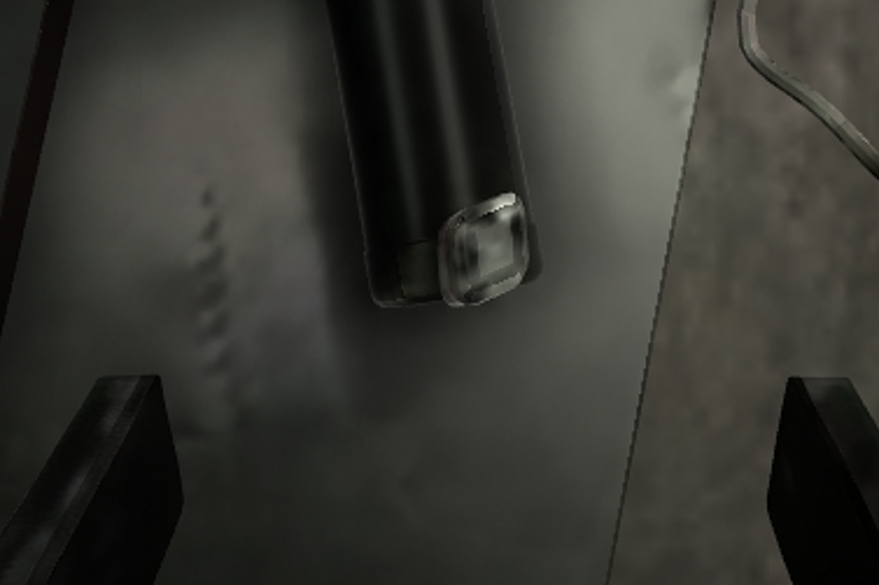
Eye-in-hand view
From where the picture was taken, the black cylinder near (446, 248) is about 8 inches away.
Lining up the fingers on the point at (479, 409) means moving them 0 inches right and 3 inches down.
Looking down the gripper's axis, the fingertips are behind the point at (479, 409) by 4 inches.
Pointing the fingers straight at the point at (339, 430) calls for a shift of 1 inch left and 3 inches down.
